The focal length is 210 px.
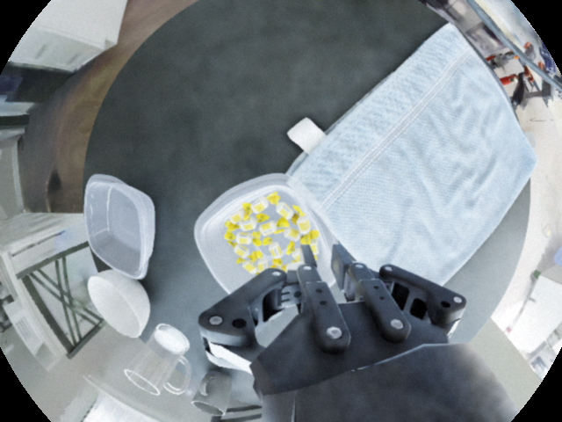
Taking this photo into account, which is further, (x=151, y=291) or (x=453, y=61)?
(x=151, y=291)

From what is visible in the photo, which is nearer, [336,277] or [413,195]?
[336,277]

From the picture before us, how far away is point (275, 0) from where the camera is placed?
0.709 feet

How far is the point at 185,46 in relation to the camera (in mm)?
248

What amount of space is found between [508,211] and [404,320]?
0.450 m

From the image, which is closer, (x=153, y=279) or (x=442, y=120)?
(x=442, y=120)

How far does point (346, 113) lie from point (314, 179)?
100 mm

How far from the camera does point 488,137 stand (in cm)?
22.5

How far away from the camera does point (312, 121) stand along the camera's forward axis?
25.5cm

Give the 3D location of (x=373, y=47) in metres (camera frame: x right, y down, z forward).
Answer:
(0.132, -0.233, 0.225)

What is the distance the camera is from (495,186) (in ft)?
0.799

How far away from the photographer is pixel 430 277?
0.300 metres

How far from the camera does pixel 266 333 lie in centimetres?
37.5

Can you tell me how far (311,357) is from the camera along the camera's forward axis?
61mm

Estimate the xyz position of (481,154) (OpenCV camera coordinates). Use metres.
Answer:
(0.330, -0.093, 0.235)

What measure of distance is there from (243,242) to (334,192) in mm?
146

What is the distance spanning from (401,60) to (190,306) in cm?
56.6

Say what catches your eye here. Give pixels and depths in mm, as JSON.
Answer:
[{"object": "white bowl", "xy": [116, 309], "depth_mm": 370}, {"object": "clear glass mug", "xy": [164, 338], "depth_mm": 369}, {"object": "chair", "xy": [56, 257], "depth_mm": 574}, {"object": "sweet", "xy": [276, 253], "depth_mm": 308}, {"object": "empty clear lunch box", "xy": [110, 212], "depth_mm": 341}]
